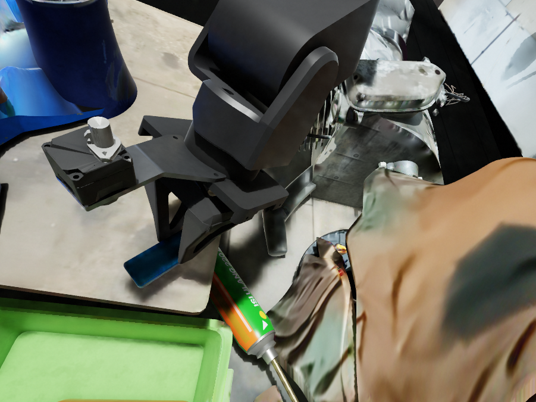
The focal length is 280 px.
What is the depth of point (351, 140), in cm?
47.3
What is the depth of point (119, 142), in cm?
12.7
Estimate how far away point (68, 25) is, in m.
0.234
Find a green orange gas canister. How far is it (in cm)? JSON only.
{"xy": [247, 319], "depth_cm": 39.1}
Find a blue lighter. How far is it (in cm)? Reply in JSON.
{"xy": [162, 251], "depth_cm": 24.5}
